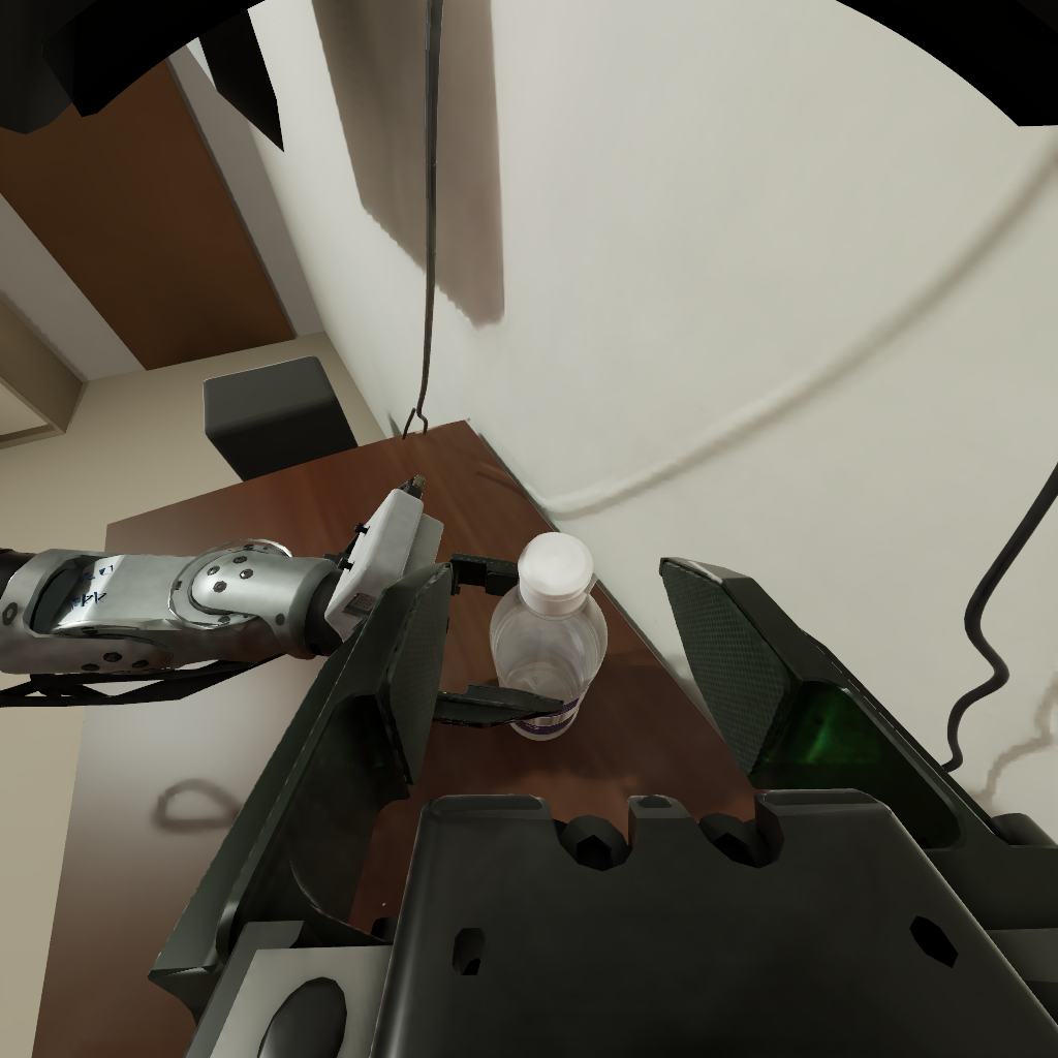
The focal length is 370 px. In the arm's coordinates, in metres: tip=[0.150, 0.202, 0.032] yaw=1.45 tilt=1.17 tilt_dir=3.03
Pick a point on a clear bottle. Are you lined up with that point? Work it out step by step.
Clear bottle: pixel (522, 656)
Where the gripper would land if it went straight down: (546, 680)
Gap right in the image ≈ -0.012 m
Gap up in the image ≈ 0.009 m
Image right, in the arm's axes = (cos(yaw), sin(yaw)) = (cos(1.45), sin(1.45)) = (0.121, 0.993)
Image up, in the arm's axes = (-sin(yaw), cos(yaw)) = (-0.993, 0.121)
Move = gap right × image right + gap up × image up = -0.012 × (0.121, 0.993) + 0.009 × (-0.993, 0.121) = (-0.010, -0.011) m
Goal = tip + move = (0.150, 0.202) + (-0.010, -0.011) = (0.140, 0.191) m
Distance to move = √((-0.010)² + (-0.011)²) = 0.015 m
Lined up (within 0.02 m)? 0.015 < 0.02, so yes
